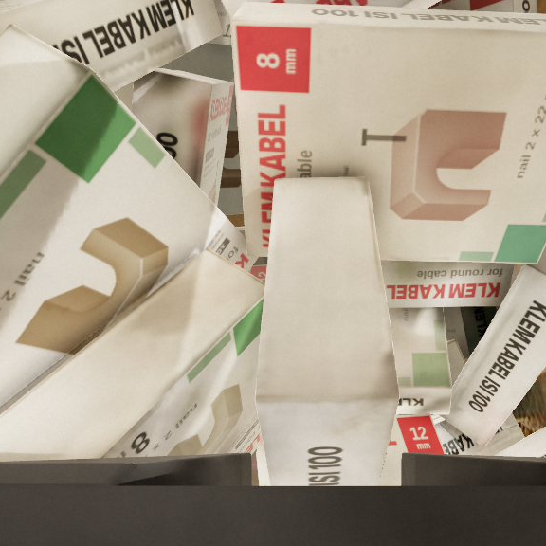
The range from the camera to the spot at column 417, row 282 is 18 cm.
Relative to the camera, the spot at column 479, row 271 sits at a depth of 17 cm.
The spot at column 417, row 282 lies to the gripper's right.
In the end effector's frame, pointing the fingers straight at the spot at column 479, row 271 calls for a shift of 6 cm to the right and 5 cm up.
